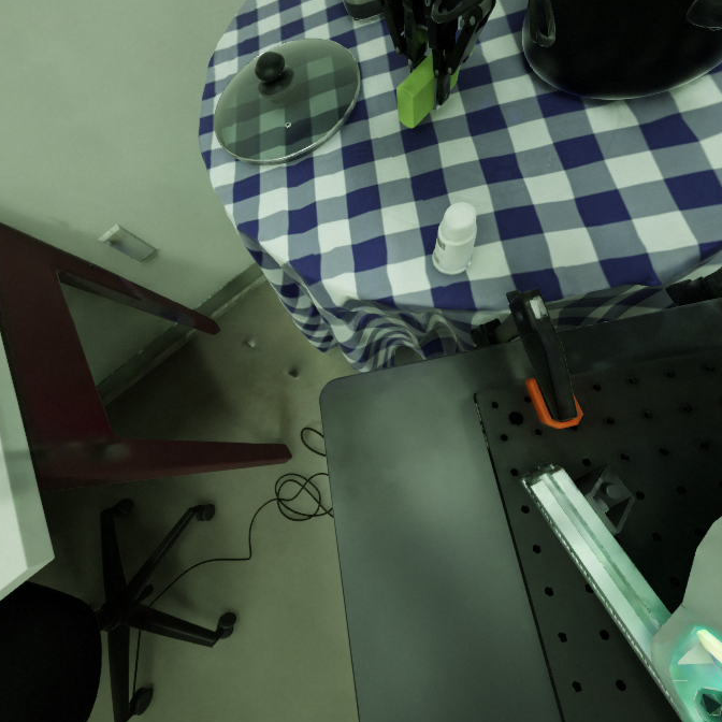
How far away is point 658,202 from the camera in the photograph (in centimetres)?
25.6

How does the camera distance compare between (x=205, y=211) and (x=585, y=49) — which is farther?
(x=205, y=211)

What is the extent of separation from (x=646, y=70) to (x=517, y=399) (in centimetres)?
38.0

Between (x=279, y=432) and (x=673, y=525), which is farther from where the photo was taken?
(x=279, y=432)

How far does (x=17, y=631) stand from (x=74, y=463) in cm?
61.9

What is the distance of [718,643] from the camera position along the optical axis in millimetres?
122

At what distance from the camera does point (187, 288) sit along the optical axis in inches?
42.38

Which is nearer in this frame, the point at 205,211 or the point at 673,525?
the point at 673,525

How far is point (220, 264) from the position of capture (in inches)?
42.29

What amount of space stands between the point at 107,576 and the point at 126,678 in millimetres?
323

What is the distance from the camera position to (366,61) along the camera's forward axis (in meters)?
0.39

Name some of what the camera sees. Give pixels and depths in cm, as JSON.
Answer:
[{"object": "desk chair", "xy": [30, 680], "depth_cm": 65.3}, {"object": "green bottle", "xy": [420, 91], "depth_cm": 28.5}, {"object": "white shaker", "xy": [463, 214], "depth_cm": 22.8}]

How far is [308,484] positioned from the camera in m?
1.04

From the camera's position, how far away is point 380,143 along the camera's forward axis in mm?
350

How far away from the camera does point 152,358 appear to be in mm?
1262

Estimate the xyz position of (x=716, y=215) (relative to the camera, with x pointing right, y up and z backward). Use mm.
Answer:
(358, 149, -242)

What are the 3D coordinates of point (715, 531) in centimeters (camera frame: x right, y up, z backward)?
(19.3, -9.1, -14.0)

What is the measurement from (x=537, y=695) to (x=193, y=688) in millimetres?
1415
